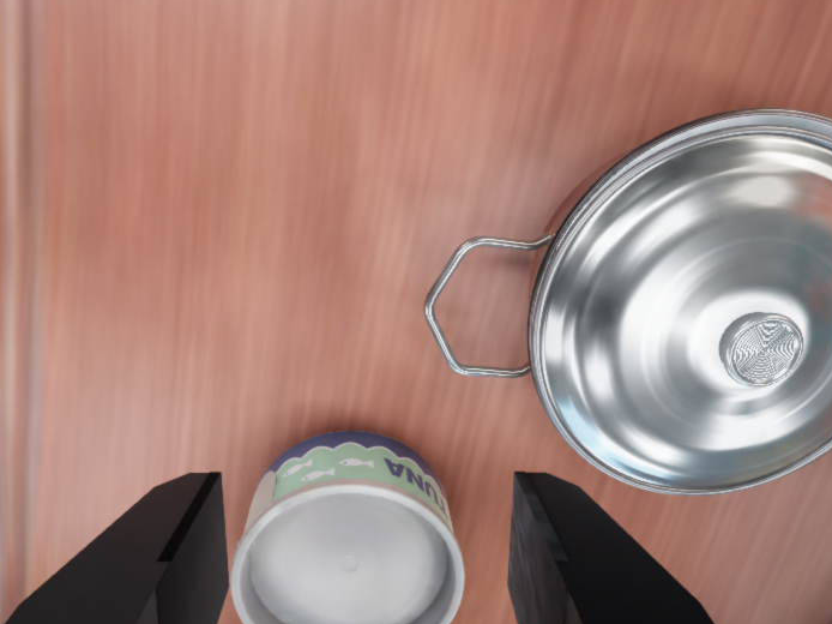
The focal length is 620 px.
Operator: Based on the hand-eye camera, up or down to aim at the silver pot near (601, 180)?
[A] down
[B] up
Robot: B
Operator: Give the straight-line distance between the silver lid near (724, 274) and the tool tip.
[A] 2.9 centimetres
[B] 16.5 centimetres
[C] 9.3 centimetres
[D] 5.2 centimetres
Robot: C
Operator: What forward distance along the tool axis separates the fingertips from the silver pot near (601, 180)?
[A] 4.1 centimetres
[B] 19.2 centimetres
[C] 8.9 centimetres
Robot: A
